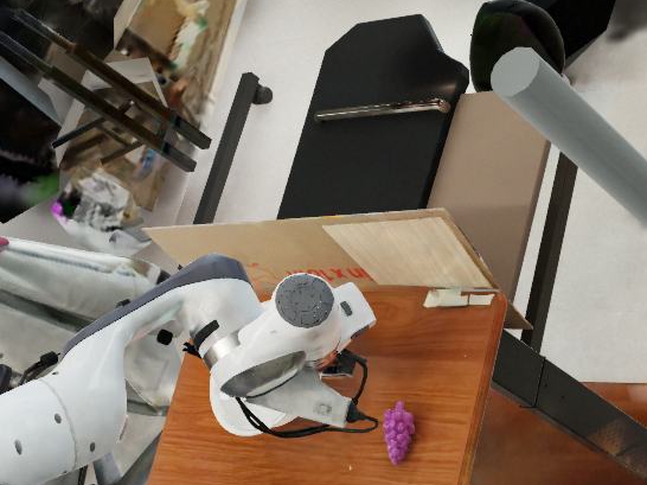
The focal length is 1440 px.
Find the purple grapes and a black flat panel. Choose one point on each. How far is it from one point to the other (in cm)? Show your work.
Purple grapes: at (399, 439), depth ≈ 194.3 cm
Black flat panel: at (389, 66), depth ≈ 248.1 cm
Offset in the image plane ≈ 56.7 cm
Depth offset = 248.1 - 194.3 = 53.8 cm
Straight-line distance = √(offset in the image plane² + depth offset²) = √(56.7² + 53.8²) = 78.2 cm
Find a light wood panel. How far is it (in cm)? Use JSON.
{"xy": [383, 256], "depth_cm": 204.5}
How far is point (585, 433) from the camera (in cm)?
220.4
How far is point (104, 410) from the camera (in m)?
1.596
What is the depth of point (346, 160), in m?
2.446
